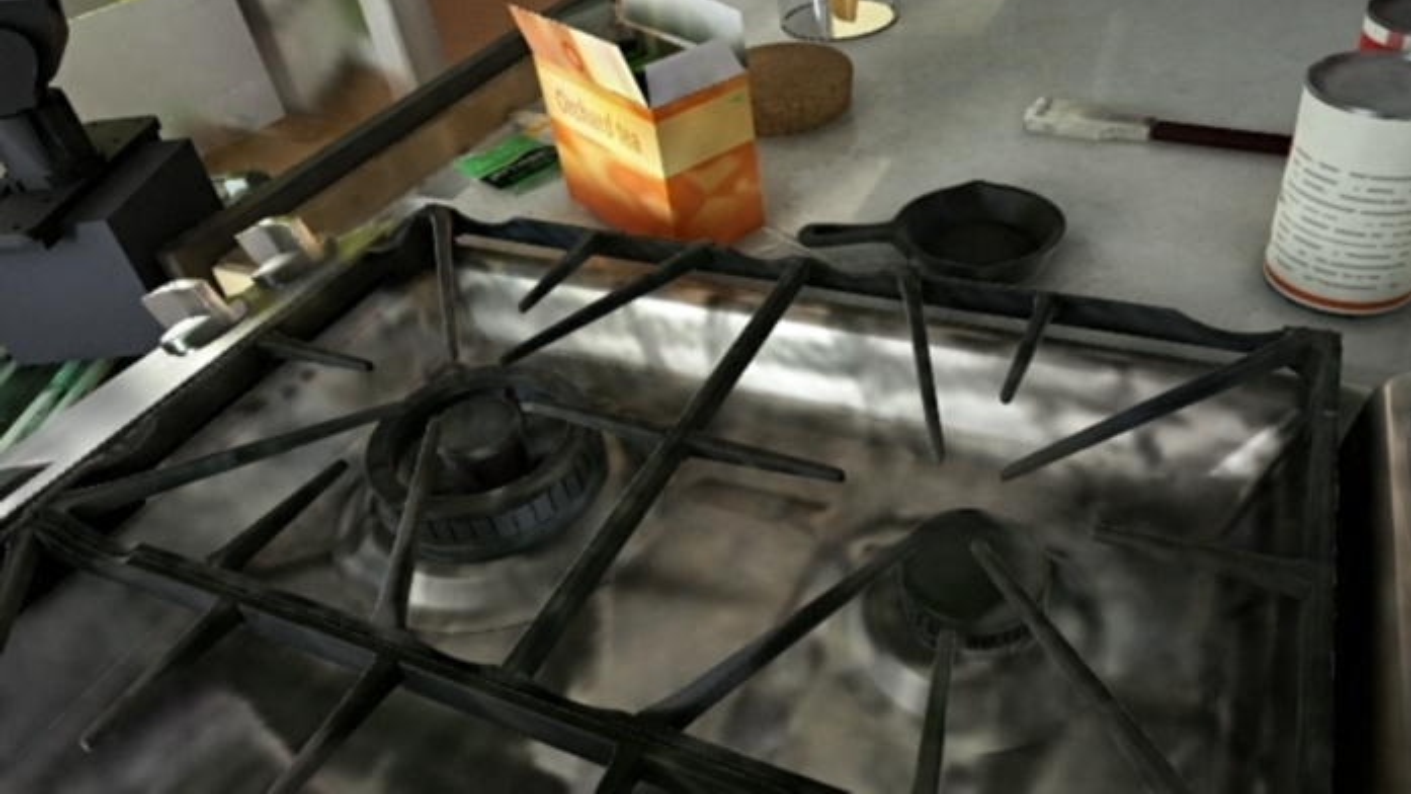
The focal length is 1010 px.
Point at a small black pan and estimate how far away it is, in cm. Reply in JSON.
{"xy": [1003, 221], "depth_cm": 60.9}
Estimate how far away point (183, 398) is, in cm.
48.6
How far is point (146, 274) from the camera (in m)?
0.791
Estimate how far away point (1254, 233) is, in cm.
58.1
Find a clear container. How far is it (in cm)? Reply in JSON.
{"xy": [826, 1], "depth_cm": 85.4}
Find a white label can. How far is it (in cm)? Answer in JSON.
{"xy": [1351, 175], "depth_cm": 47.0}
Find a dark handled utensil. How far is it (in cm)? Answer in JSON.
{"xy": [1077, 120], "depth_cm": 69.2}
